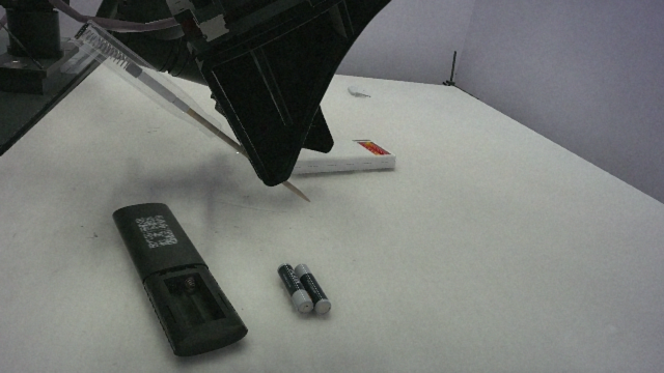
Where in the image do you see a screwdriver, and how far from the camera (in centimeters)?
(90,39), 20.1 centimeters

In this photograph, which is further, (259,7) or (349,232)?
(349,232)

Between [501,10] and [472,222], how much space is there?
2.243 ft

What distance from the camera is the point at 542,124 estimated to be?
33.56 inches

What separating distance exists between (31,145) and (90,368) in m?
0.318

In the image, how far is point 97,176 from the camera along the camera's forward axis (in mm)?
439

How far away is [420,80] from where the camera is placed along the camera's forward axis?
114.7 cm

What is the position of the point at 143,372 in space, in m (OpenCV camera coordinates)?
(-0.093, 0.092, 0.246)

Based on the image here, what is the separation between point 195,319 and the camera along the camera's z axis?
280 mm

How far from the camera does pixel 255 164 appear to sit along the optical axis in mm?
245

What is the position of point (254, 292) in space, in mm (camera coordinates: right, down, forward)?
(-49, 68, 318)

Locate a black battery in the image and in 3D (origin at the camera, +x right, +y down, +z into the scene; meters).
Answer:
[292,284], at (-0.025, 0.062, 0.316)

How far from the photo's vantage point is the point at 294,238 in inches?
15.27

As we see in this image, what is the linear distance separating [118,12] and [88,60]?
55.8 centimetres

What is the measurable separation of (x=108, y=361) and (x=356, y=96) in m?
0.684

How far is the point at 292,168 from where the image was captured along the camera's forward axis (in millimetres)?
254

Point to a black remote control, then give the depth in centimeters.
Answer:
[167, 262], 30.7 centimeters

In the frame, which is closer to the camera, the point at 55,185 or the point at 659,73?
the point at 55,185

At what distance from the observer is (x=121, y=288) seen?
0.303 meters

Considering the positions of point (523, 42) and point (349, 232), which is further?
point (523, 42)
